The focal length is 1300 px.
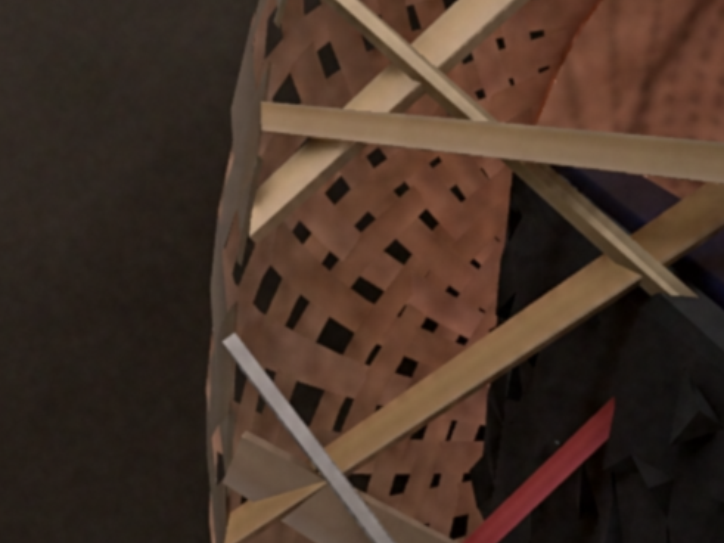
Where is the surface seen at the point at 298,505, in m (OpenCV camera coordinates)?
(-0.003, 0.012, 0.065)

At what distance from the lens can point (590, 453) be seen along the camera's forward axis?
2.57 inches

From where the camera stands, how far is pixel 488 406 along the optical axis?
91 mm

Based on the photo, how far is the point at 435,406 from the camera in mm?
63

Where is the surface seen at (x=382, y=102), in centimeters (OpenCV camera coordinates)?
(0.1, -0.8, 6.3)

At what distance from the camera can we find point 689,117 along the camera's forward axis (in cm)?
17.8

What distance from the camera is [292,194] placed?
63mm

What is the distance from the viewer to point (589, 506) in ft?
0.23

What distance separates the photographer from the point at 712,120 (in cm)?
17.9

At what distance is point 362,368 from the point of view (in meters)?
0.15

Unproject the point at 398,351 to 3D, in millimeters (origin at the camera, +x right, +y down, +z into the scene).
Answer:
(4, 10, 157)

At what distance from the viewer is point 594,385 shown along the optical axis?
0.07 m
